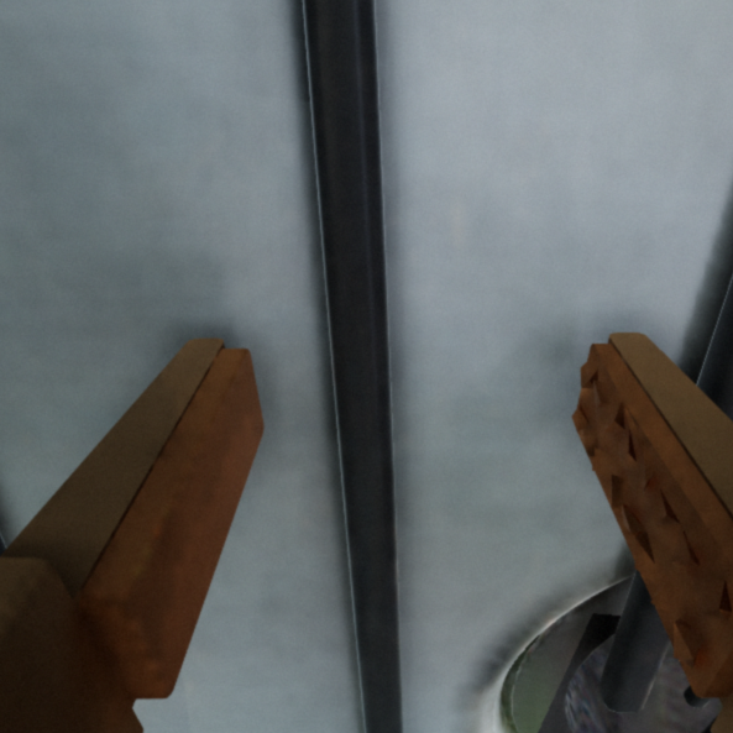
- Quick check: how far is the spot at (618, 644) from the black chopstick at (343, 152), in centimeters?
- Best guess: 9.8 centimeters.
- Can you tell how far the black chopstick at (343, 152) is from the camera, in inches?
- That's 2.3 inches.
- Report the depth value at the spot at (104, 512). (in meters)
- Roughly 0.041 meters.
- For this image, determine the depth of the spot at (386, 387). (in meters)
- That's 0.071 meters.
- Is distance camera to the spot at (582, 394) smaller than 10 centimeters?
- yes
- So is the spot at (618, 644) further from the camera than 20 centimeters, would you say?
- no
